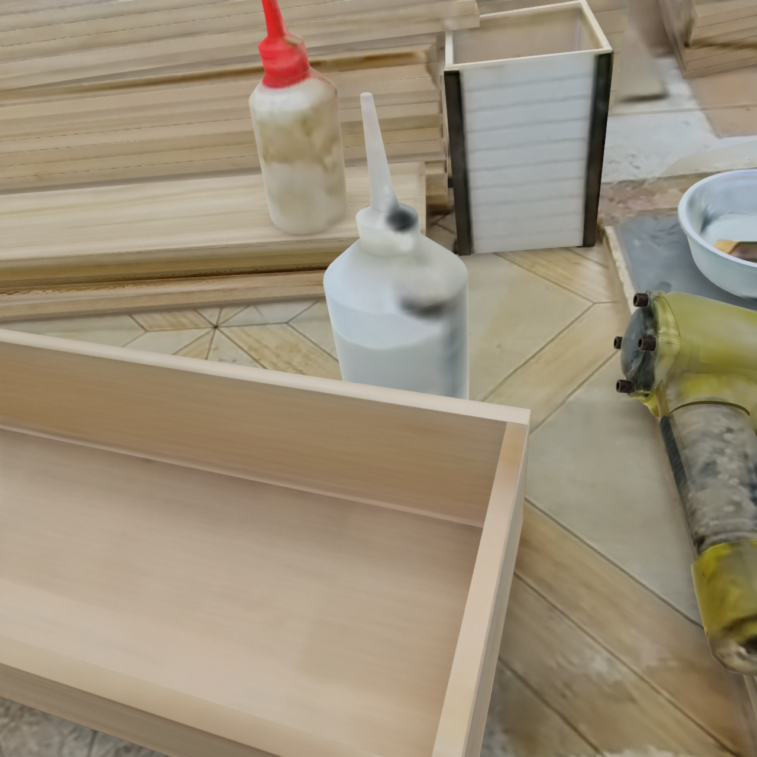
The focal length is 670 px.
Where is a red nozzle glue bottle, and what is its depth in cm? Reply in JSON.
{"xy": [312, 142], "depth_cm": 42.5}
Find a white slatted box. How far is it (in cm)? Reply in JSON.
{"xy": [506, 103], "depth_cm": 44.6}
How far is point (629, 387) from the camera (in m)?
0.382
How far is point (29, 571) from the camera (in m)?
0.382
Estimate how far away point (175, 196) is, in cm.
52.9
